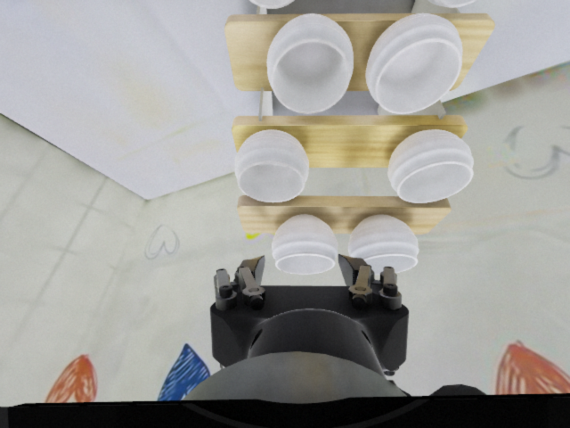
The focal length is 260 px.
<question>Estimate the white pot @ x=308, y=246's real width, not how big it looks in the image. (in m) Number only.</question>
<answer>0.058</answer>
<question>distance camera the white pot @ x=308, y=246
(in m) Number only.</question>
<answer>0.215</answer>
